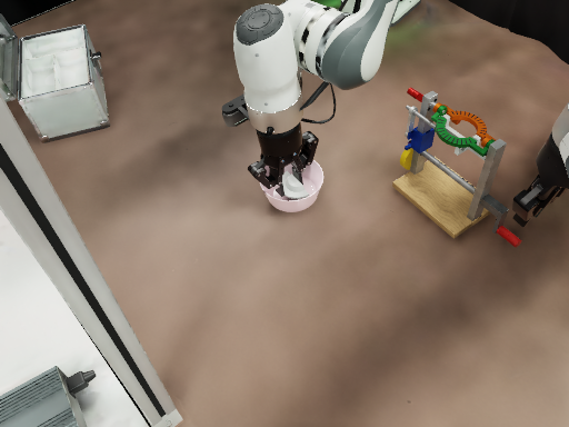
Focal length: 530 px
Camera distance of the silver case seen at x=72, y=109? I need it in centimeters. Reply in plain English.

The camera is separated from the silver case seen at x=72, y=109 by 112.7 centimetres.

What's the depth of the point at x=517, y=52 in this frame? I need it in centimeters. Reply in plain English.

The depth of the point at x=517, y=52 is 126.9 centimetres.

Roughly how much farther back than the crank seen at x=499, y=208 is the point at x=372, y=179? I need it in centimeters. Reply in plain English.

The front-to-back separation from the crank seen at x=499, y=208 back to the point at x=372, y=179 is 16.3 centimetres.

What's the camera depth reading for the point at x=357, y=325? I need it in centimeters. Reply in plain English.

The point at x=357, y=325 appears at a camera distance of 84.2 centimetres.

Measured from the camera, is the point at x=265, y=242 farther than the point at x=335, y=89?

No.

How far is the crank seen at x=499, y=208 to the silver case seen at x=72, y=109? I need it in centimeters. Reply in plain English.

The crank seen at x=499, y=208 and the silver case seen at x=72, y=109 are 87.0 centimetres apart.

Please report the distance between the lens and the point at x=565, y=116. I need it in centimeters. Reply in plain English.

From where the picture was taken, the point at x=565, y=116 is about 65.2 centimetres away.

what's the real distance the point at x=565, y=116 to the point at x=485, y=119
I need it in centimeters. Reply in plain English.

The point at x=485, y=119 lies at a distance from the point at x=565, y=116 of about 48.5 centimetres.

